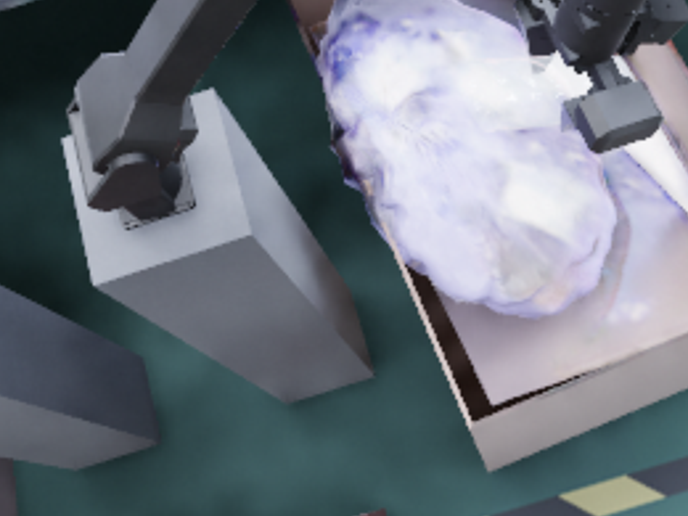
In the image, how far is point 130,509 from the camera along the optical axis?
1.409 meters

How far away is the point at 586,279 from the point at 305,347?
0.369 metres

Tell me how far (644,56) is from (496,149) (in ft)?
0.739

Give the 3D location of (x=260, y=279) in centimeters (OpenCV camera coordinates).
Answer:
(-7.7, 2.1, 88.7)

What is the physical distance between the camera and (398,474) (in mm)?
1349

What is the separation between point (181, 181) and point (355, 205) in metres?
0.707

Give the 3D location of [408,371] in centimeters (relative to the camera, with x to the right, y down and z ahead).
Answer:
(9.7, 17.0, 139.2)

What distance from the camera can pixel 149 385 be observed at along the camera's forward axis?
1.463 m

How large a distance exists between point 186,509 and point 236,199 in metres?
0.746

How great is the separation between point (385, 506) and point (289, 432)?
18.2cm

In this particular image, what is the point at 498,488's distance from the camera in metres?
1.316

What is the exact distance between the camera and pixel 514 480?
1316 mm

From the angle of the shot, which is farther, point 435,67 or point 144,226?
point 435,67

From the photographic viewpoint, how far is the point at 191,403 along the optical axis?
1.441m

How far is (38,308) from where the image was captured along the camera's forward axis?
1.169 metres

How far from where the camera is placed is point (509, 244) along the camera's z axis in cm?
90.6

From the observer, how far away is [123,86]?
66.2 centimetres

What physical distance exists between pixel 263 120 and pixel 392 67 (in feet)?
2.038

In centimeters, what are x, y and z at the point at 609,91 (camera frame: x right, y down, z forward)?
(20.9, -13.0, 73.5)
